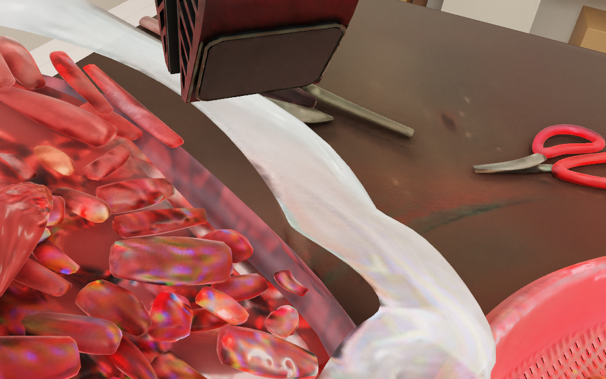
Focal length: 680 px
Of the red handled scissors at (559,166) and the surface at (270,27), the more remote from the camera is the red handled scissors at (559,166).
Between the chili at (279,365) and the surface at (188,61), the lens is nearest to the surface at (188,61).
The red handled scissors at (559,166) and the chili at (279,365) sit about 45.0 cm from each other.
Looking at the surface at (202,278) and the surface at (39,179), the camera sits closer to the surface at (202,278).
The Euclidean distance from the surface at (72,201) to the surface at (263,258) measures 7.7 cm.
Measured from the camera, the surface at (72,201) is 26.0 cm away.
